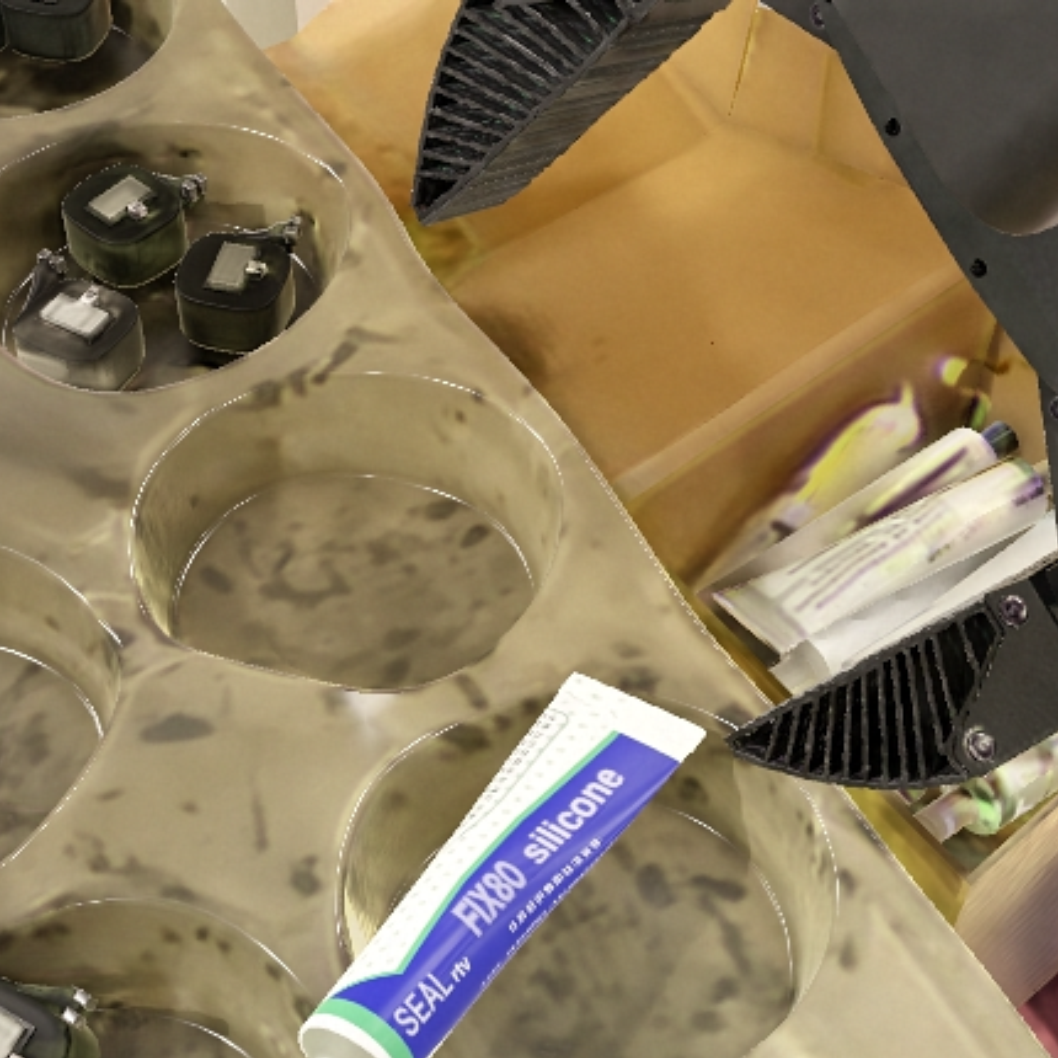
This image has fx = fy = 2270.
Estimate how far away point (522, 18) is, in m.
0.386
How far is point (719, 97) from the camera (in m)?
0.866
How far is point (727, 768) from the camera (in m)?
0.526
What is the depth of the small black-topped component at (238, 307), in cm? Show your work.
True span ≈ 3.4 cm
Edges: (238, 234), (238, 353)
Span in pixels = 353 − 234 = 119 px
Distance from the camera = focal length × true span ÷ span in pixels = 2270 × 3.4 ÷ 119 = 64.9 cm
